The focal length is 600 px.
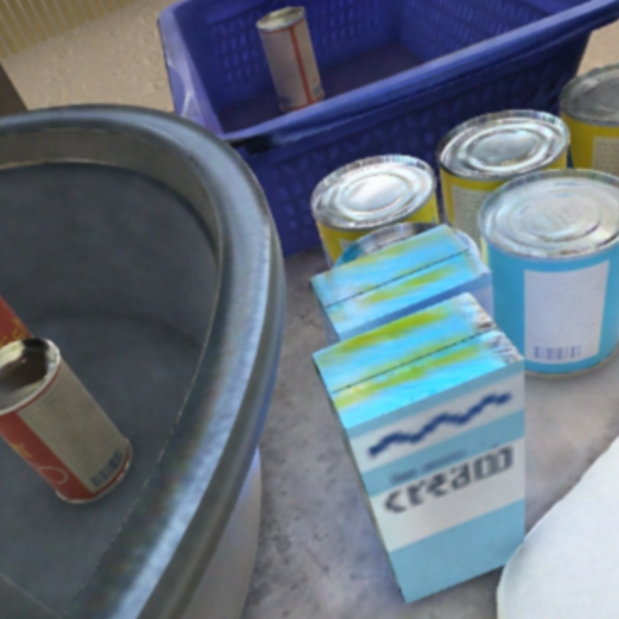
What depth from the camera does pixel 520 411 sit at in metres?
0.196

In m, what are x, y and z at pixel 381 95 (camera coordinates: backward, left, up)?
(-0.376, -0.043, 0.128)

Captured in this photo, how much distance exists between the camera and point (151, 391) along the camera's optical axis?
0.395m

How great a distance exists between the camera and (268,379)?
0.184 m

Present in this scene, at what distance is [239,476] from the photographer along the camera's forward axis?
0.162 meters

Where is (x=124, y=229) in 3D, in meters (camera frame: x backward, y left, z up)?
(-0.408, 0.125, 0.054)

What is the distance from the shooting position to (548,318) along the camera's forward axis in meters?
0.307

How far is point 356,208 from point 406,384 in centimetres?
18.7

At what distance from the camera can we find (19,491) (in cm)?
35.8

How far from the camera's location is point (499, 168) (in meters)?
0.349

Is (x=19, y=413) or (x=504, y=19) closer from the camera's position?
(x=19, y=413)

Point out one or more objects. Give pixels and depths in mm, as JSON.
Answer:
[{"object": "carton", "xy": [405, 384], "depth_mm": 184}]

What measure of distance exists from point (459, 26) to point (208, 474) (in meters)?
0.568

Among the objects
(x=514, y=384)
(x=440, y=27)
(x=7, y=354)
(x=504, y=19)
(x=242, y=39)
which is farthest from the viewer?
(x=242, y=39)

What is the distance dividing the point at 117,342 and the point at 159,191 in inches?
5.65

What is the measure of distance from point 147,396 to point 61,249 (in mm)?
143

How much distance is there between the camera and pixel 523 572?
0.245 m

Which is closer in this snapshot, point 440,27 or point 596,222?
point 596,222
